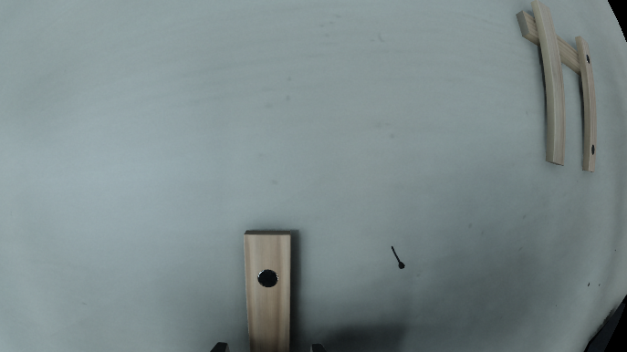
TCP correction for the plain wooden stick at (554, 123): Right: 6.6 in / up: 3.9 in.
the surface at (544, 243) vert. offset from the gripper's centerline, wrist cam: Up: 1.0 in.
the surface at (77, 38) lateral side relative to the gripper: Left.
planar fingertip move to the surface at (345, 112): Right: 1.2 in / up: 3.6 in.
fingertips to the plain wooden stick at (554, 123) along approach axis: 1.0 in.
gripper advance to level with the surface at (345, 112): 1.4 in.
